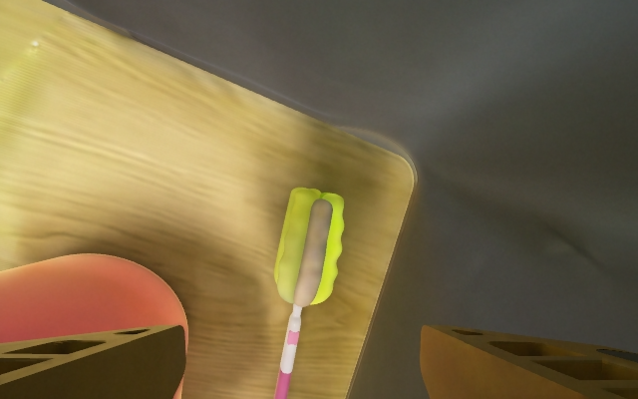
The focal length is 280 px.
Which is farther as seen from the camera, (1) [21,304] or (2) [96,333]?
(1) [21,304]

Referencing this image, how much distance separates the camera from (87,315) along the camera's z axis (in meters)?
0.140

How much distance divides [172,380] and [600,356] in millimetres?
91

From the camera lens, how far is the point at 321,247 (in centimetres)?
22.3

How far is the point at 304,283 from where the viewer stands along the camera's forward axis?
0.224 meters

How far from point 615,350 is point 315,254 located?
0.182 meters

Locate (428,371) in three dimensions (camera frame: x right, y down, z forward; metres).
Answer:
(0.028, 0.045, 0.073)

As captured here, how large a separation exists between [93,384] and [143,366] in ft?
0.045

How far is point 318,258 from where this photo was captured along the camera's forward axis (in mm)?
223

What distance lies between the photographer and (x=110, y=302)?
16.2 centimetres

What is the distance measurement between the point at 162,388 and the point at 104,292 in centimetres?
13.5

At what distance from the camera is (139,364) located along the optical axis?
0.059 metres

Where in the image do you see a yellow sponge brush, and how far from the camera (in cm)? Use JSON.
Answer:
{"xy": [304, 253], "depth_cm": 22.6}

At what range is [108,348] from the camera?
2.01 inches

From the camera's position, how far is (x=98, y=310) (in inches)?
5.85

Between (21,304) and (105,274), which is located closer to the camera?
(21,304)

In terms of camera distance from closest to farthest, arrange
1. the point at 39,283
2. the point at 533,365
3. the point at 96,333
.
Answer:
the point at 533,365, the point at 96,333, the point at 39,283

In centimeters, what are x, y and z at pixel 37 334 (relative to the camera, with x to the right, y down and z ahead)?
(-11.4, 5.4, 11.2)
